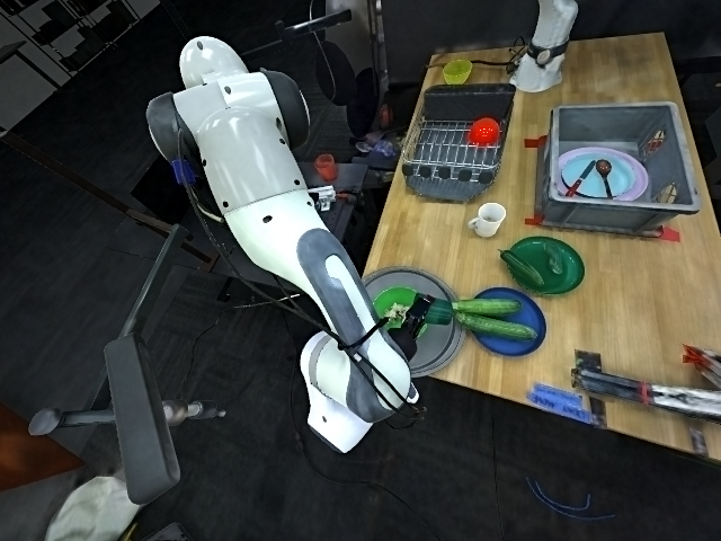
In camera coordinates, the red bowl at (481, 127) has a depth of 33.5 in.
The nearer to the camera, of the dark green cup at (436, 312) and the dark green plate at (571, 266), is the dark green cup.
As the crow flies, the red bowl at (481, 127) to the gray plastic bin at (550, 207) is 14.5 in.
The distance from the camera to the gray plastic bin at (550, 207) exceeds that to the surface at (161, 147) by 15.2 in.
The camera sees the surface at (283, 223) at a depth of 11.0 in.
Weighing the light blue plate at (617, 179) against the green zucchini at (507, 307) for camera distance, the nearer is the green zucchini.
